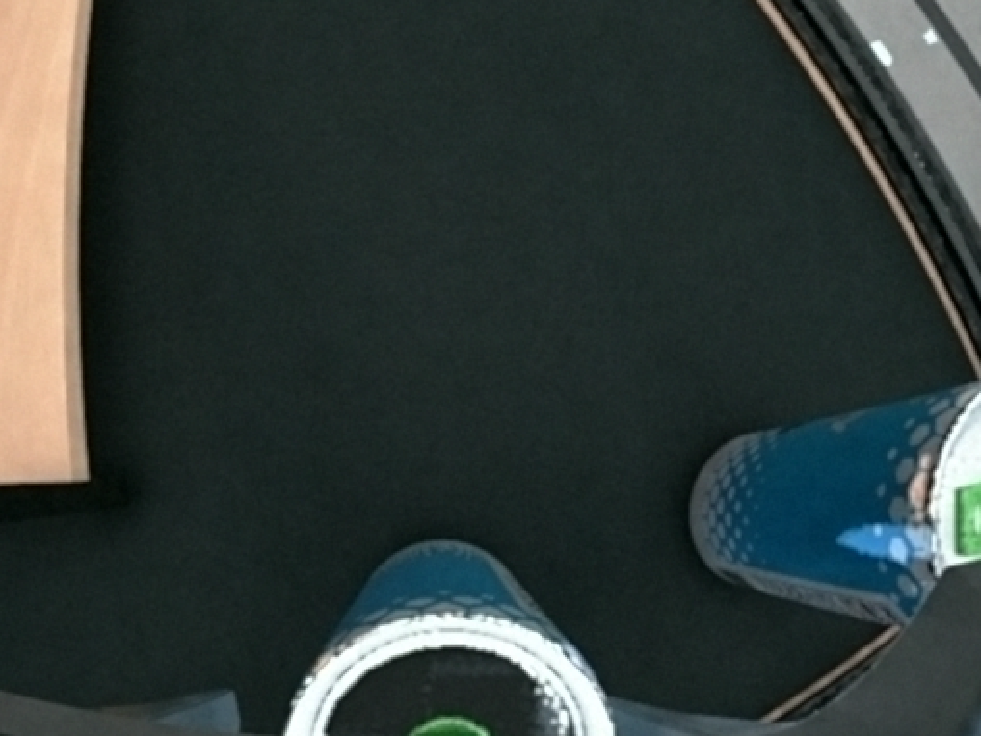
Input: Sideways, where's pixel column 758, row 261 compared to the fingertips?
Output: right: 5.0 inches
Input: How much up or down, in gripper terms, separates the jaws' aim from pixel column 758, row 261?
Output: up: 2.3 inches
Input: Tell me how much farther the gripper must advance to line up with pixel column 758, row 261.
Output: 5.6 inches
